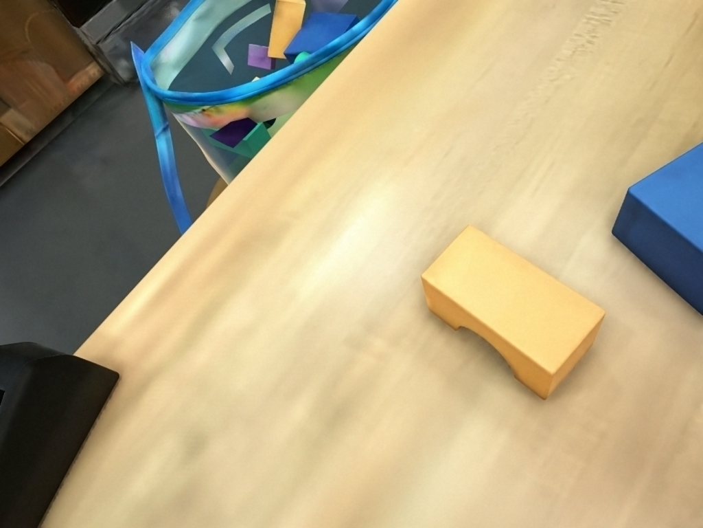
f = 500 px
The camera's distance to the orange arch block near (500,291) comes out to 22.9 centimetres.
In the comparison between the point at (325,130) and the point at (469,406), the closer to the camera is the point at (469,406).
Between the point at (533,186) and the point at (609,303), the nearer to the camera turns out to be the point at (609,303).
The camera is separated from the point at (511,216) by 29.4 centimetres.
